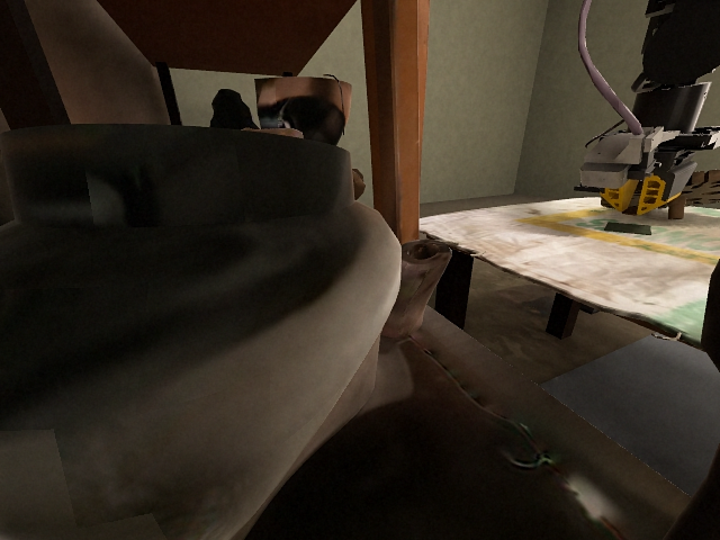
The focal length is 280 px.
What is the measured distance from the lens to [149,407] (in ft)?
0.206

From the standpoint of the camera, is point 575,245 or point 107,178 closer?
point 107,178

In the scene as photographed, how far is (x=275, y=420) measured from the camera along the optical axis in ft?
0.262

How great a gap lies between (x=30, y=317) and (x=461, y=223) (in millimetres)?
450

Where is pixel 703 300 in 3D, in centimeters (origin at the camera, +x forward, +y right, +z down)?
(20.1, 25.0, 2.3)

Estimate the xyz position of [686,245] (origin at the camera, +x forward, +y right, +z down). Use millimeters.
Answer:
(312, 370, -27)

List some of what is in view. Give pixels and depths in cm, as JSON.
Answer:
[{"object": "dark green square", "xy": [638, 228], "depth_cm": 37.2}]

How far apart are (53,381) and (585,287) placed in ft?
0.987

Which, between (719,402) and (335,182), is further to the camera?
(719,402)

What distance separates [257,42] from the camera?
1082 millimetres

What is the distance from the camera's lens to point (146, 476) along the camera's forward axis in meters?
0.065

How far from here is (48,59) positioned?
0.583m

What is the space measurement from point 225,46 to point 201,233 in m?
1.449

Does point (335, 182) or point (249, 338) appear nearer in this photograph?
point (249, 338)

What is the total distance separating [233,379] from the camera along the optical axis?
71 mm

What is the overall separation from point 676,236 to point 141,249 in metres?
0.530

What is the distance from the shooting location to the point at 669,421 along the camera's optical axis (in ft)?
1.528

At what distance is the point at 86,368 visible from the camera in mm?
63
